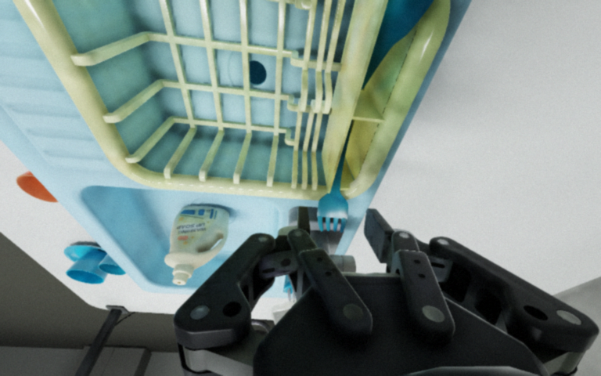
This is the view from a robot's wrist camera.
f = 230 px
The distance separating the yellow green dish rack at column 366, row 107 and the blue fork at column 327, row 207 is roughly 76 mm.
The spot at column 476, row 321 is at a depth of 74 mm.
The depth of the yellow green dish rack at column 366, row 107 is 143 mm.
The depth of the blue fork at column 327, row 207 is 175 mm.
